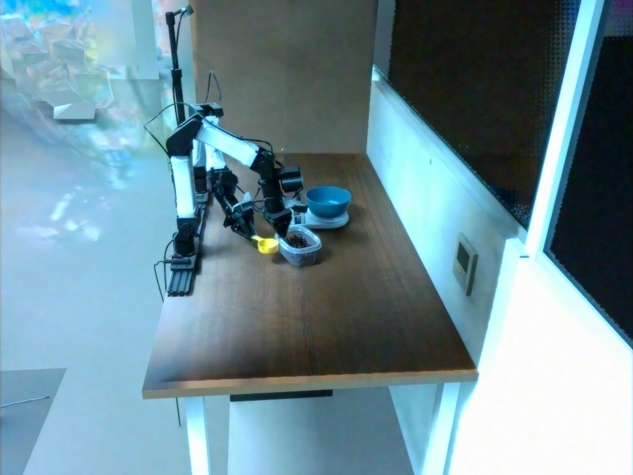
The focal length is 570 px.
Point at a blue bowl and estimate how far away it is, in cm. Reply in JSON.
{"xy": [316, 200], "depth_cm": 214.2}
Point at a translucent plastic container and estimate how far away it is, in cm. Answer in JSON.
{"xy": [303, 257], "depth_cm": 178.9}
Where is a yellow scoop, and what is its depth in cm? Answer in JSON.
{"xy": [272, 247], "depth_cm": 176.1}
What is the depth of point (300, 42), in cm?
255.1
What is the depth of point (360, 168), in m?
2.62
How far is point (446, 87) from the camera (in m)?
1.71
